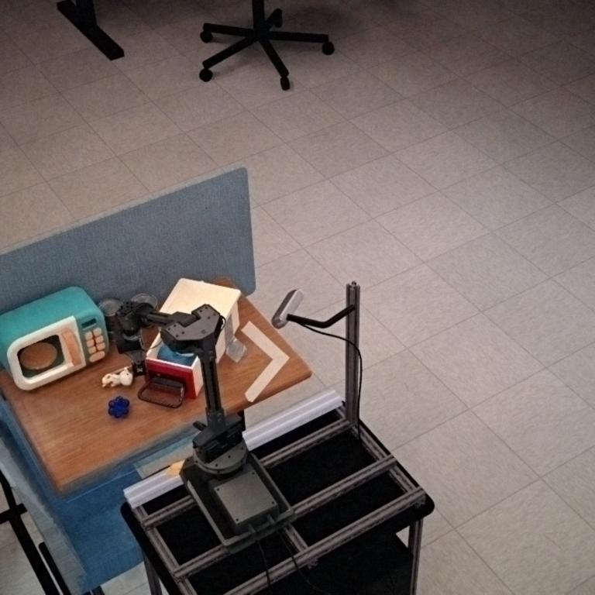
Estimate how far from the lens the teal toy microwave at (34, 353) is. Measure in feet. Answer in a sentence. That's 6.9 ft.
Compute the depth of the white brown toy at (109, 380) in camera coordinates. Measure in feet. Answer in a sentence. It's about 7.0 ft away.
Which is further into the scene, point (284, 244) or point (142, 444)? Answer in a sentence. Point (284, 244) is the farther one.
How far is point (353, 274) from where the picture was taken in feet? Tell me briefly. Approximately 11.2 ft.
